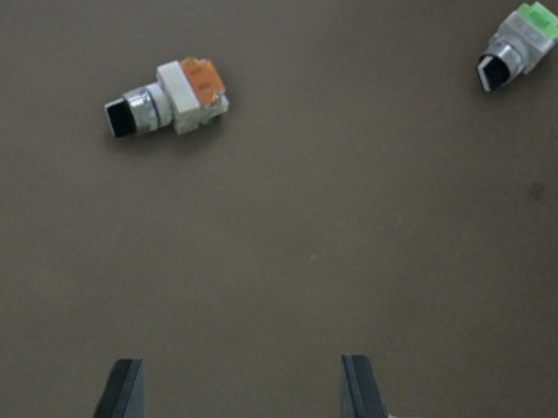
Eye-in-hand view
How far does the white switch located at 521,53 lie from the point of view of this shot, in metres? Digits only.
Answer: 0.579
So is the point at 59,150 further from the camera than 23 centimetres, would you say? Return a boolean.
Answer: true
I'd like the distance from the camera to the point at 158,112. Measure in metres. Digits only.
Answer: 0.506
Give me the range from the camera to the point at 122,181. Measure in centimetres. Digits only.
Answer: 50.9
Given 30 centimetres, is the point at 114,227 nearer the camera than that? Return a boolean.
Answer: false
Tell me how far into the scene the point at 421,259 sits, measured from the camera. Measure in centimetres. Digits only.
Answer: 52.7
